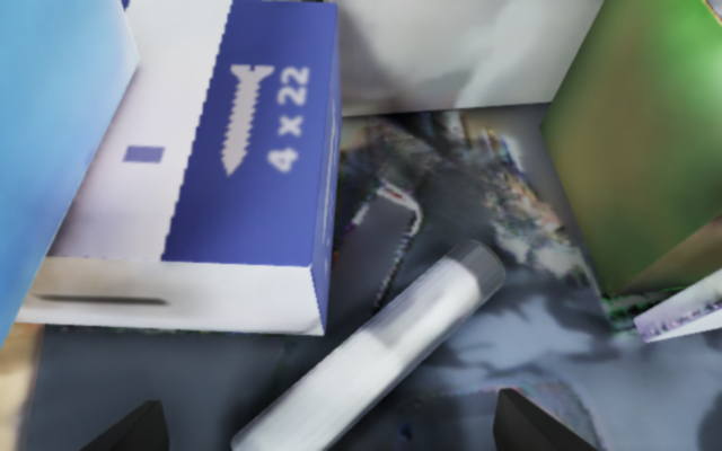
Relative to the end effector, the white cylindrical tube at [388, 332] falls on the right.
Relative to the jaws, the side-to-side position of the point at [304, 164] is 0.005 meters left.
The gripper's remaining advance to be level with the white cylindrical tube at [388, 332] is 0.017 meters.
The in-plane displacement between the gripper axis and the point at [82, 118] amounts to 0.049 meters left and 0.064 meters up.
